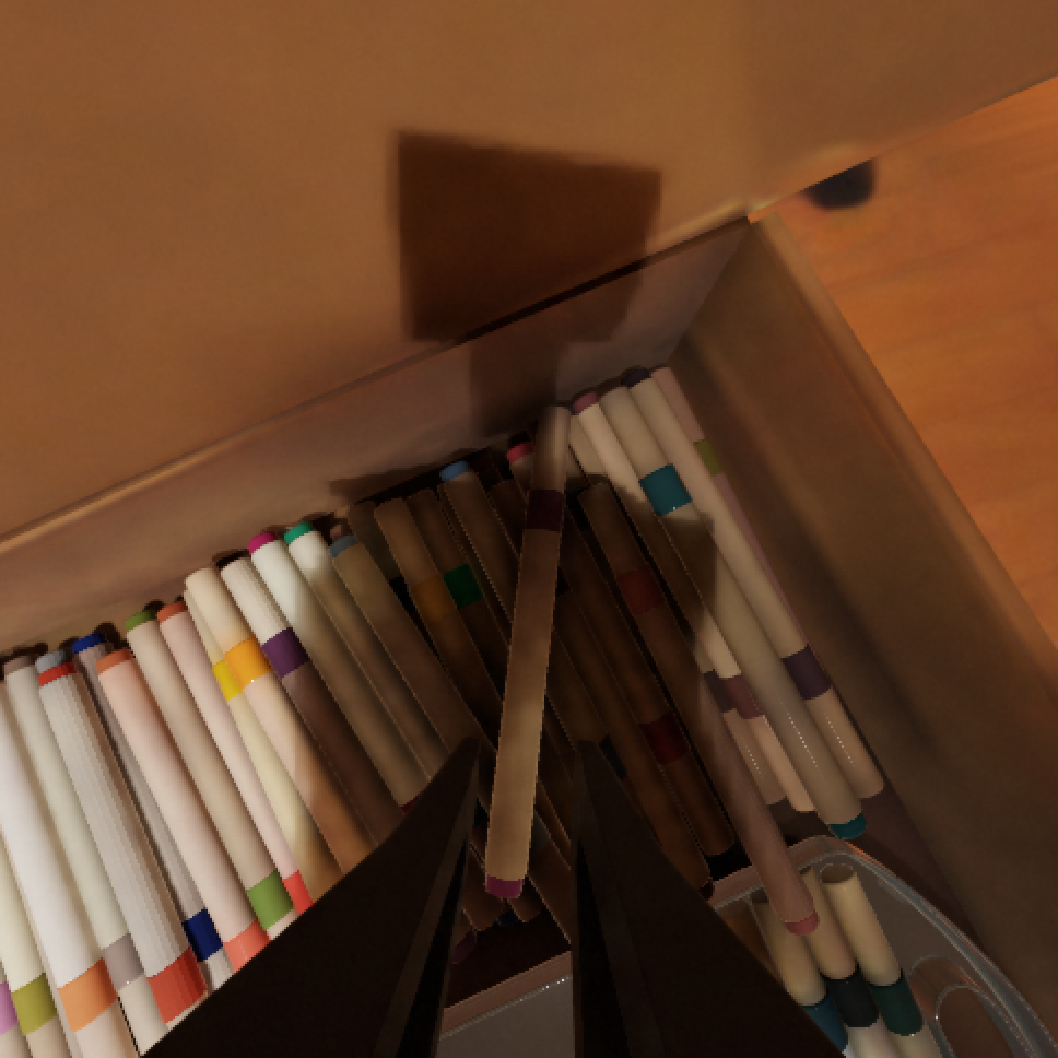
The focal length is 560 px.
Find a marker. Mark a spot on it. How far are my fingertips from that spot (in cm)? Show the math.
Where the fingertips would meet: at (525, 766), depth ≈ 10.4 cm
Marker: at (519, 722), depth ≈ 14.2 cm
Forward = object depth − fingertip depth = 14.2 − 10.4 = 3.8 cm
Right of the fingertips ≈ -0.1 cm
Down from the fingertips ≈ 0.9 cm
Straight-line distance = √(forward² + right² + down²) = √(3.8² + (-0.1)² + 0.9²) = 3.9 cm
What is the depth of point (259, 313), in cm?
9.8
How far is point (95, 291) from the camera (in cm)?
8.8
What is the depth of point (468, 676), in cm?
16.0
